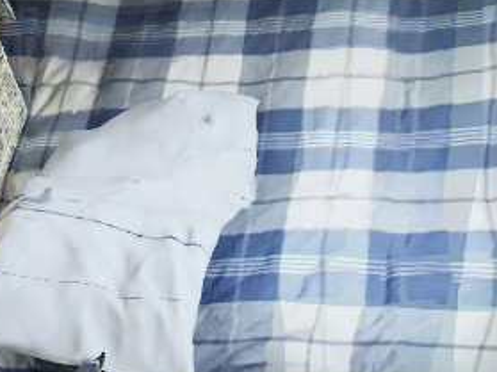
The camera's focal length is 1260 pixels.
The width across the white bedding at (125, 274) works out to 0.40m.
